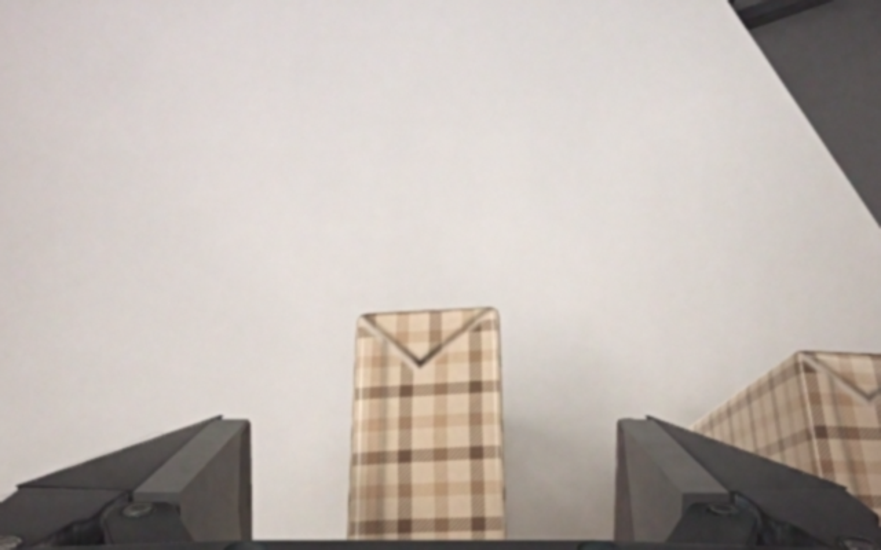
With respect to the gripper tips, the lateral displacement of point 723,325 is 0.10 m to the right.
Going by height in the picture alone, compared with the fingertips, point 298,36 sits higher.
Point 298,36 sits 0.24 m from the gripper's fingertips.
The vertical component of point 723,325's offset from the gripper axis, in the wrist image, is 0.01 m up.
